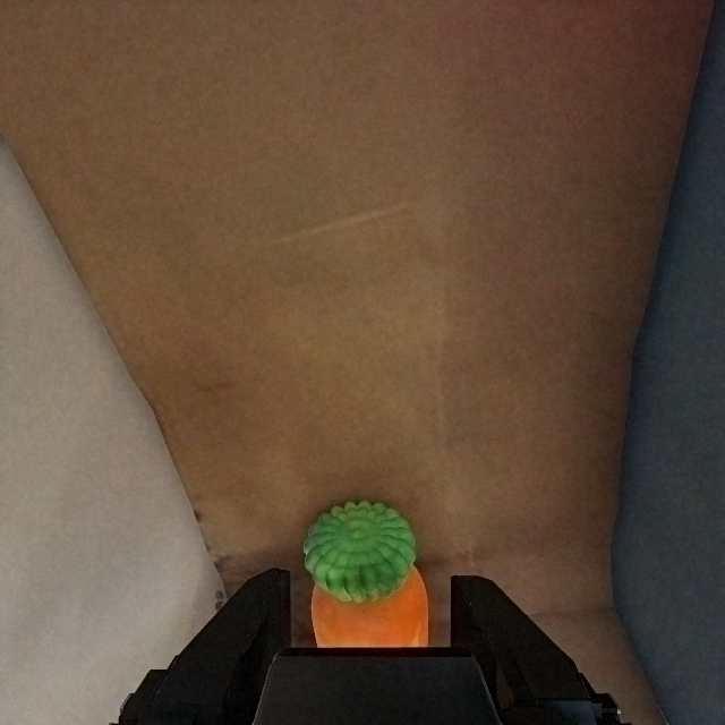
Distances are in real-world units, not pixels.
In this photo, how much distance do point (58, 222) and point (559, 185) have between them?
120mm

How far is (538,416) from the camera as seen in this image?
120mm

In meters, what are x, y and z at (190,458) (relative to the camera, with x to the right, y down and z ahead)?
(-0.058, 0.032, 0.128)

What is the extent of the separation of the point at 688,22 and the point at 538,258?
5.0 cm

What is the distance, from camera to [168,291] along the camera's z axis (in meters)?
0.101

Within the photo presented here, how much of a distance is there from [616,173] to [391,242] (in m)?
0.054

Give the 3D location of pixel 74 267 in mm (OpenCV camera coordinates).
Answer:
(-74, -24, 98)

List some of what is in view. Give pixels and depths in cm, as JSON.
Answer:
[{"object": "orange toy", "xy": [352, 581], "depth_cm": 9.8}]

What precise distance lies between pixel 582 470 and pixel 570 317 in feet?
0.183

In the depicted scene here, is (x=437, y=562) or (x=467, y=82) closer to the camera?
(x=467, y=82)

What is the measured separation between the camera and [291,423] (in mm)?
122

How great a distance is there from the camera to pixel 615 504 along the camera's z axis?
131 mm

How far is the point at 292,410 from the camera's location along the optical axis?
12.1 centimetres

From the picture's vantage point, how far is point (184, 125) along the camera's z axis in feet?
0.271

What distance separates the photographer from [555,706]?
0.067 m

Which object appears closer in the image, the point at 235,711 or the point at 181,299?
the point at 235,711

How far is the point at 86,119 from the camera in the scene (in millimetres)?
82

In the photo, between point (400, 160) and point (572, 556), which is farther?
point (572, 556)
